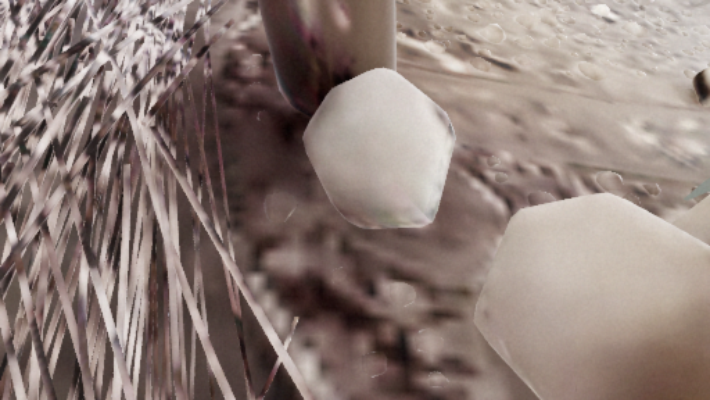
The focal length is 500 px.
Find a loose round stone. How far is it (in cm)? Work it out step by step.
Pixel: (393, 147)
Opposite edges: (321, 185), (450, 121)
Size in pixels = √((450 - 321)² + (185 - 121)²) = 144 px
True size ≈ 6.0 cm
Depth = focal length × true size / size in pixels = 500 × 6.0 / 144 = 20.8 cm
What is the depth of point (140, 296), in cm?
19.4
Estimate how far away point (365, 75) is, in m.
0.226
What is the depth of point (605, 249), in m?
0.172
